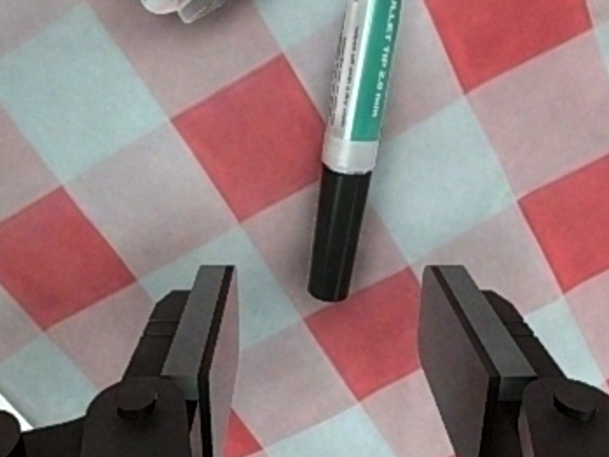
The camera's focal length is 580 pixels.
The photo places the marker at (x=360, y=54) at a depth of 0.158m.
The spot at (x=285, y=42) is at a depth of 0.163m.
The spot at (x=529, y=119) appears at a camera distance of 0.179m.
